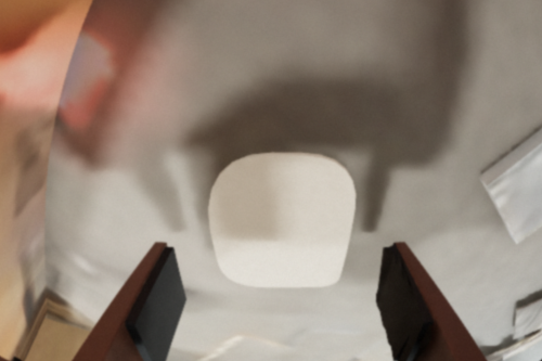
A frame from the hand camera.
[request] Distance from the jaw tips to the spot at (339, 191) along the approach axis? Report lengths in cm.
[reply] About 1.6 cm along the axis.
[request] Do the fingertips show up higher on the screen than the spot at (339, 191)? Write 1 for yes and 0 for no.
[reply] 0.
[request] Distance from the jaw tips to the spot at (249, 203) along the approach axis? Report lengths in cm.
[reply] About 1.7 cm along the axis.
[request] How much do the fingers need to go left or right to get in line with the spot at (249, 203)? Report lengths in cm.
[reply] About 1.1 cm left.
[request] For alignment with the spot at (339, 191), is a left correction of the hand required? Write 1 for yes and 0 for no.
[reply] 0
